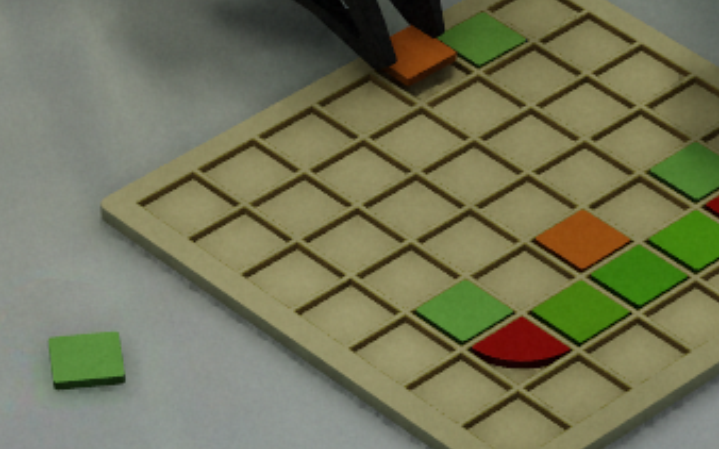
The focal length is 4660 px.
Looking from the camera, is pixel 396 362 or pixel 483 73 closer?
pixel 396 362

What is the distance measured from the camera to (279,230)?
1.68 metres

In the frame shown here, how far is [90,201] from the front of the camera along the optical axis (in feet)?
5.61

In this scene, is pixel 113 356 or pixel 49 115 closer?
pixel 113 356

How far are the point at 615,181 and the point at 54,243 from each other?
20.6 cm

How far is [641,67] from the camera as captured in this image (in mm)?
1763

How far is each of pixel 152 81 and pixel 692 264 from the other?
234 mm

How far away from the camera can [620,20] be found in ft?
5.84

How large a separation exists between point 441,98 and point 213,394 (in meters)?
0.18

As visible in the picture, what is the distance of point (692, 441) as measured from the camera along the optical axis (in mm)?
1599

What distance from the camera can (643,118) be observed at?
1738 millimetres

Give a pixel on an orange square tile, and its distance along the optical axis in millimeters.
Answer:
[420, 60], 1750 millimeters

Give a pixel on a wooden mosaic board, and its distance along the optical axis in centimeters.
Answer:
(383, 235), 168.4 centimeters

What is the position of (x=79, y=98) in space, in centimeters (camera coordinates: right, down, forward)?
(-10.5, -4.7, 175.9)

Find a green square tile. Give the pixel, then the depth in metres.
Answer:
(103,347), 1.636 metres

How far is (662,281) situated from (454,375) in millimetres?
88

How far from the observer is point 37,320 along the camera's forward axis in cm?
165.6

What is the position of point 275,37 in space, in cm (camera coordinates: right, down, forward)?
(-3.2, -7.2, 178.9)

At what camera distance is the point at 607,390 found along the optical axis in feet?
5.30
